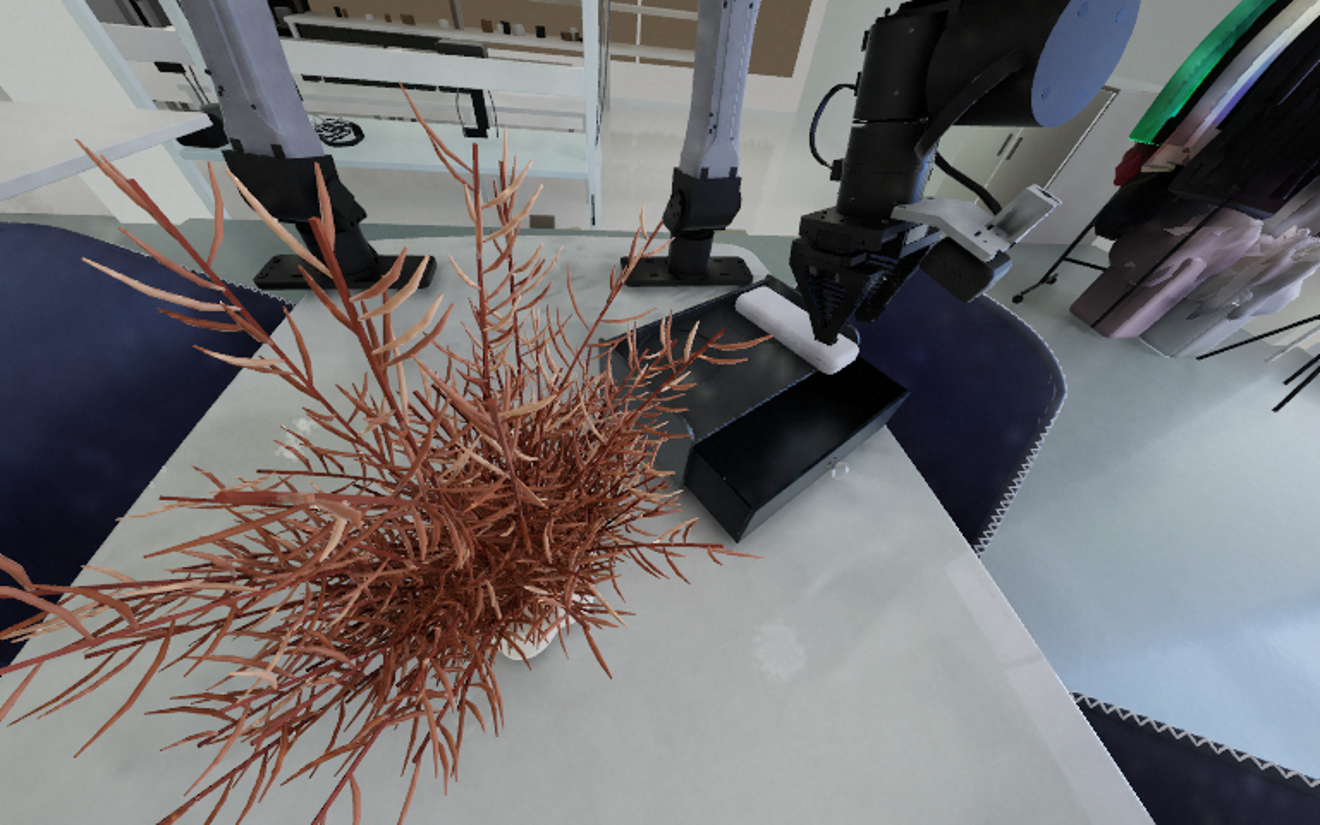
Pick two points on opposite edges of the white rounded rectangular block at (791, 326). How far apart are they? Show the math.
True size ≈ 13.4 cm
Edges: (743, 294), (848, 364)
Apparent size = sqrt((848 - 743)^2 + (364 - 294)^2) = 126 px
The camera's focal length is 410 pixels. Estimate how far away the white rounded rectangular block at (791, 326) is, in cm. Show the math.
Distance from the camera = focal length * true size / apparent size = 410 * 13.4 / 126 = 43.6 cm
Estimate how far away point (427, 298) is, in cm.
53.6
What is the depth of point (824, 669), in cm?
29.2
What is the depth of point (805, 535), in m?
0.361
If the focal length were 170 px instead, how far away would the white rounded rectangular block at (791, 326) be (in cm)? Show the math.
Distance from the camera = focal length * true size / apparent size = 170 * 13.4 / 126 = 18.1 cm
